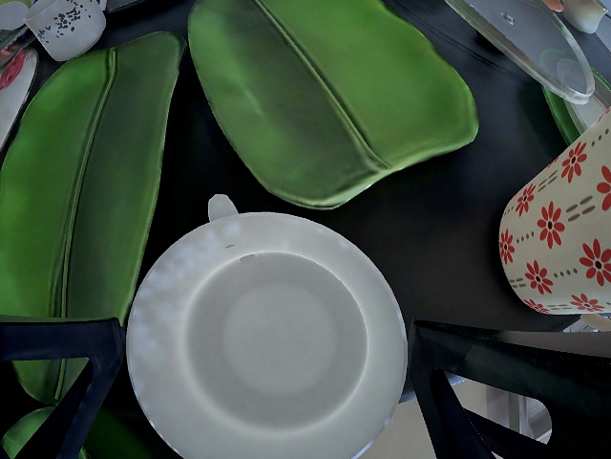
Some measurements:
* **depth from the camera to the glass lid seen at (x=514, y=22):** 159 mm
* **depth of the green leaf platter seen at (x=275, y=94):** 158 mm
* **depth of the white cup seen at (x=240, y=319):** 120 mm
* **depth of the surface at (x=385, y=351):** 69 mm
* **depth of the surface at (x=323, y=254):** 79 mm
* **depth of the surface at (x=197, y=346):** 110 mm
